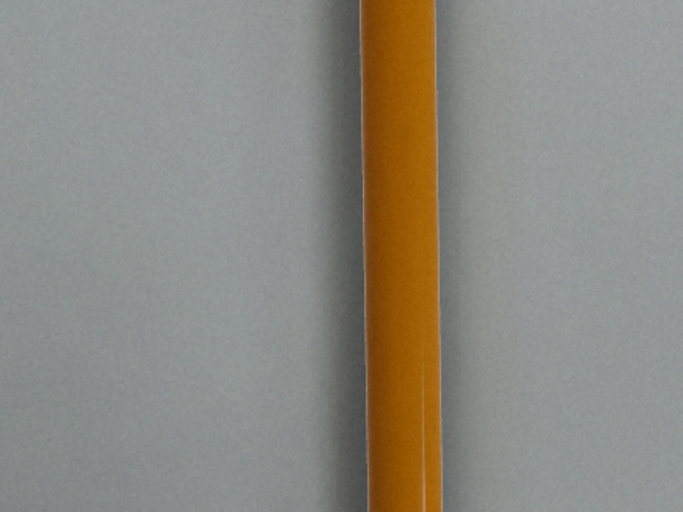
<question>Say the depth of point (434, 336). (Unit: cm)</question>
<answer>Approx. 10.9 centimetres</answer>
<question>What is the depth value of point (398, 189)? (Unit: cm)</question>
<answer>Approx. 10.8 centimetres</answer>
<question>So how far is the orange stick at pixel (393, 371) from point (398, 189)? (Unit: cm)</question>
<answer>Approx. 1.0 centimetres</answer>
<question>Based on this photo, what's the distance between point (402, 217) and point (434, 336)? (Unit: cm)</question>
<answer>Approx. 0.7 centimetres</answer>
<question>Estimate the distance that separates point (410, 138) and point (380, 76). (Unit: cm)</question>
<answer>Approx. 0.4 centimetres</answer>
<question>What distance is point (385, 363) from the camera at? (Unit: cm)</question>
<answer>Approx. 10.9 centimetres</answer>
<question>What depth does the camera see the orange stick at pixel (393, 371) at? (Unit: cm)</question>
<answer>Approx. 10.9 centimetres</answer>
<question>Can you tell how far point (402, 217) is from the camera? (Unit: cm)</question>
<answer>Approx. 10.8 centimetres</answer>
